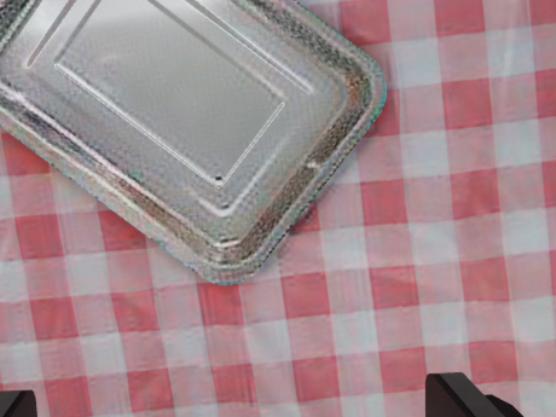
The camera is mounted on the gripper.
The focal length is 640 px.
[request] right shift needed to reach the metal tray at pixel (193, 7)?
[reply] No.
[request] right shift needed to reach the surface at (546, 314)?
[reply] Yes.
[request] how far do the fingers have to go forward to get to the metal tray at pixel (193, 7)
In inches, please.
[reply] About 12.1 inches.
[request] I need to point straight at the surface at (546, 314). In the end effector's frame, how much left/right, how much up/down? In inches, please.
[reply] Right: 8.9 inches, down: 2.8 inches.
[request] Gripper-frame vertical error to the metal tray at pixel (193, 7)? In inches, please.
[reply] Up: 5.6 inches.
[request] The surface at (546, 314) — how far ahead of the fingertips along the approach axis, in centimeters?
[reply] About 29.9 centimeters.
